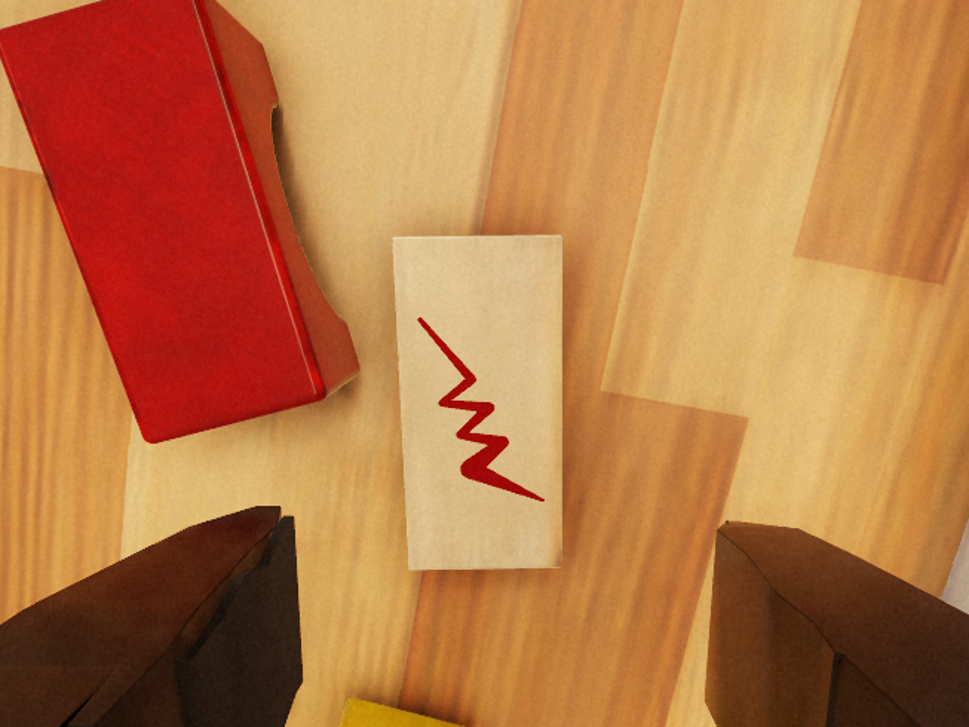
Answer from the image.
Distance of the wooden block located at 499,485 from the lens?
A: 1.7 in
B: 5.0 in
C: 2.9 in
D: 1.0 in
B
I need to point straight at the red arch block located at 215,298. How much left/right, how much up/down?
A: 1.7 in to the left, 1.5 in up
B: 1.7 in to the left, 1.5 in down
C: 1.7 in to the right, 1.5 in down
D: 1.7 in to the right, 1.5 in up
A
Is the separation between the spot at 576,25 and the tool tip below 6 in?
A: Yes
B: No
A
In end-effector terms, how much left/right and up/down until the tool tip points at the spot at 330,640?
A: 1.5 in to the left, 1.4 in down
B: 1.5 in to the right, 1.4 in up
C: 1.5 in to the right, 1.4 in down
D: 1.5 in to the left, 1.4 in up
A
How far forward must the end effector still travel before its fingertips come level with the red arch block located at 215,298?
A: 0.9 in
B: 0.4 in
A
